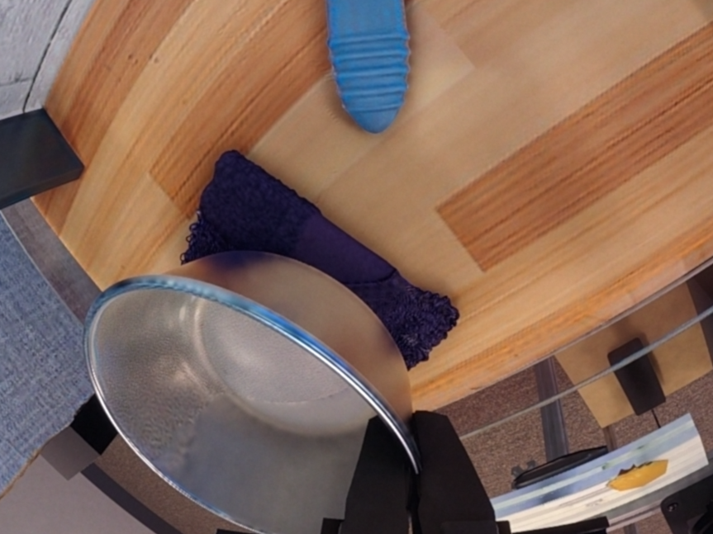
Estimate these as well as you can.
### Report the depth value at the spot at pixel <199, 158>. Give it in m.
0.150 meters.

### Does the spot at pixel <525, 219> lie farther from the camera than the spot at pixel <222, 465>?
No.

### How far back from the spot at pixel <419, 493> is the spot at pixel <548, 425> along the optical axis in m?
0.262 meters.

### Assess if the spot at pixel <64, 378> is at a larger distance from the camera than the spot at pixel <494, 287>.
Yes.

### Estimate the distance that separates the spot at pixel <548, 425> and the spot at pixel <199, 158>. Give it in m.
0.373 meters.

